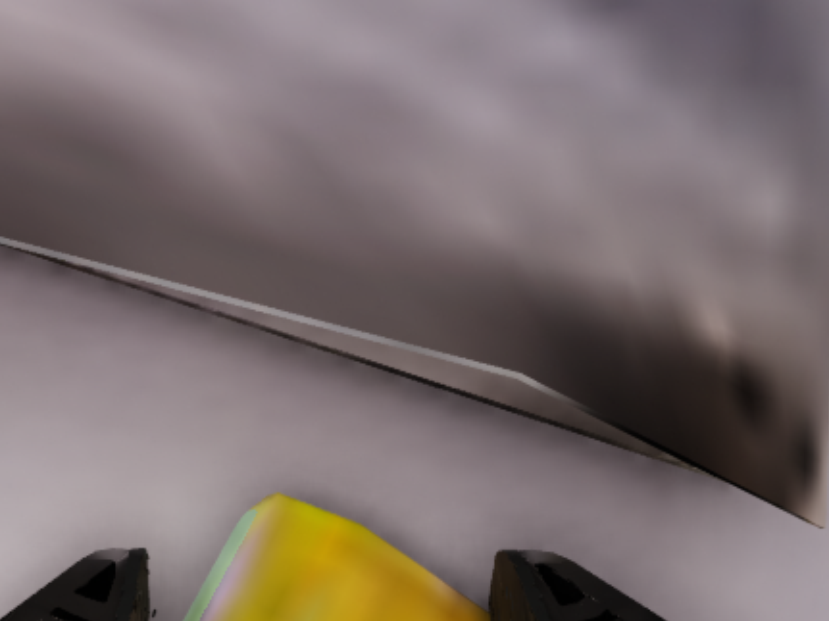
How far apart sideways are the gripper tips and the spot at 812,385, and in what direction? right by 4.3 cm
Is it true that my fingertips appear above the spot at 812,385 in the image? no
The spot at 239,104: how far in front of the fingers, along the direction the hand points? 1.1 cm
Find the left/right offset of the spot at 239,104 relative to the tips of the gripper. left by 0.7 cm
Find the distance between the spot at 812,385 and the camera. 10.8 cm
